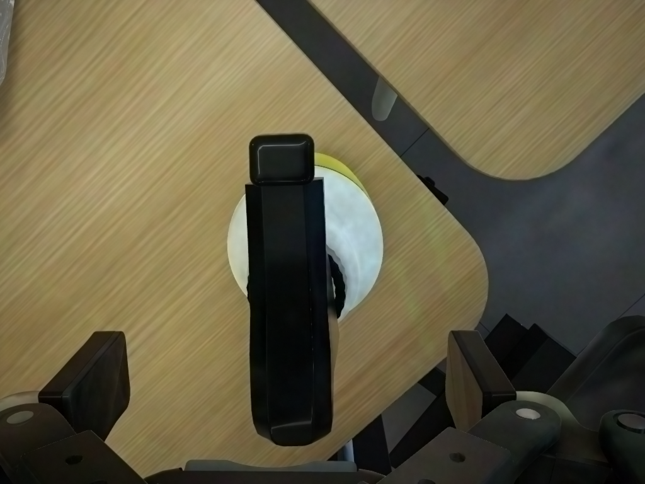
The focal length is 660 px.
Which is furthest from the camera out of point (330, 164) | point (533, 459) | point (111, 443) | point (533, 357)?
point (533, 357)

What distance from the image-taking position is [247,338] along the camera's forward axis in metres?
0.417

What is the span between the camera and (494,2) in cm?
38.0

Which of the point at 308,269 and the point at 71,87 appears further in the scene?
the point at 71,87

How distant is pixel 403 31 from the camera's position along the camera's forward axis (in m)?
0.384

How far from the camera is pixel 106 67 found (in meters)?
0.388

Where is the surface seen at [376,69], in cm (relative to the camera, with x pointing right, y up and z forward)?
(3.2, 10.2, 38.9)

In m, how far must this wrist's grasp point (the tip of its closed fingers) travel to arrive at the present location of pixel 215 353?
0.242

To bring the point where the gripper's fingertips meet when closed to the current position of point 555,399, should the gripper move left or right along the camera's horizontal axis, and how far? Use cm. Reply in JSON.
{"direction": "right", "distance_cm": 6.0}

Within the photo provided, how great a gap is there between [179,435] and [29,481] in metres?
0.337

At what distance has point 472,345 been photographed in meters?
0.160

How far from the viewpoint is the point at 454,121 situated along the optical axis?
0.393 metres

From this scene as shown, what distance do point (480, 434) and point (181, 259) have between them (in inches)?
12.20

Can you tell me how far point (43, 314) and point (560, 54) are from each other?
353 mm

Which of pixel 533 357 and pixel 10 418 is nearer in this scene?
pixel 10 418

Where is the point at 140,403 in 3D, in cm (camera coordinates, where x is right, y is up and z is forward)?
(-11.7, -10.4, 42.6)

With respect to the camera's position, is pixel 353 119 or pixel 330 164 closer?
pixel 330 164

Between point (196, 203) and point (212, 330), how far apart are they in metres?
0.081

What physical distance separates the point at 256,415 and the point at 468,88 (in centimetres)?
27.9

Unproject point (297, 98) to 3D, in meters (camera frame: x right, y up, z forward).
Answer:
(-0.015, 0.085, 0.390)

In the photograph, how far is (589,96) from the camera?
39.0 centimetres

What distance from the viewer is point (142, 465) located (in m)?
0.433

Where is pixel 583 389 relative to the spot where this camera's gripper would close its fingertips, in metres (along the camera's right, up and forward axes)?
(0.124, -0.037, 0.102)

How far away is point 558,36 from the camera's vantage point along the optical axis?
384mm

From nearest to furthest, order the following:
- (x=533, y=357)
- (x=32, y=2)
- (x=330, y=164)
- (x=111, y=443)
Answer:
1. (x=330, y=164)
2. (x=32, y=2)
3. (x=111, y=443)
4. (x=533, y=357)

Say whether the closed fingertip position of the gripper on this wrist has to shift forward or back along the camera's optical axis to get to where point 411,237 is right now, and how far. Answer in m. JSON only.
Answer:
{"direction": "forward", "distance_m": 0.216}

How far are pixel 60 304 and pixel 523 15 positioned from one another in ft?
1.083
